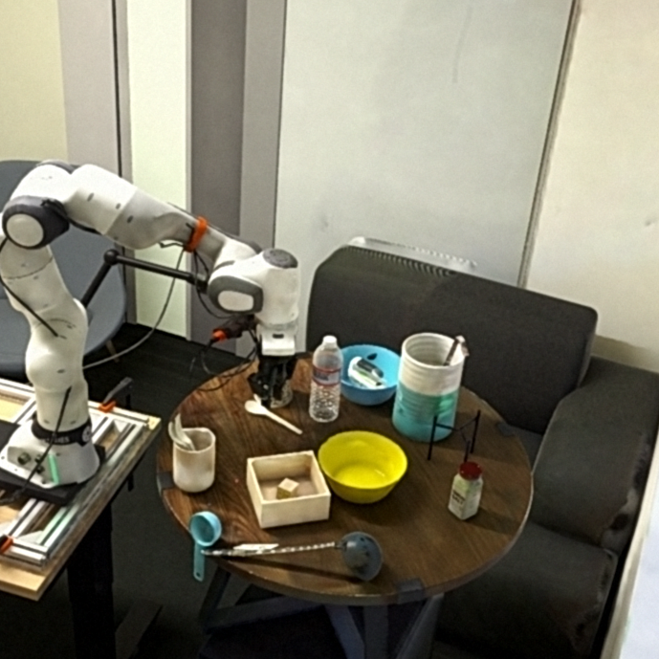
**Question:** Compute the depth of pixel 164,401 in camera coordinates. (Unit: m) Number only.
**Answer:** 3.94

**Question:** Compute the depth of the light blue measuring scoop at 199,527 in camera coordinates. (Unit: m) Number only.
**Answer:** 1.88

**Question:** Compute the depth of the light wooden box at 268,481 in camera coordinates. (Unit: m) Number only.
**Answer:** 2.01

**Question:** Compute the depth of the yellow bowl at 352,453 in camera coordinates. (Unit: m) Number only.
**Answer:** 2.07

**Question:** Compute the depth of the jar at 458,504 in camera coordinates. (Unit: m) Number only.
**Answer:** 1.96

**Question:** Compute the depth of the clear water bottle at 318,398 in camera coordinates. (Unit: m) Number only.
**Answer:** 2.16

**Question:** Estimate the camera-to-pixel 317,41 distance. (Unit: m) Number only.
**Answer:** 3.45

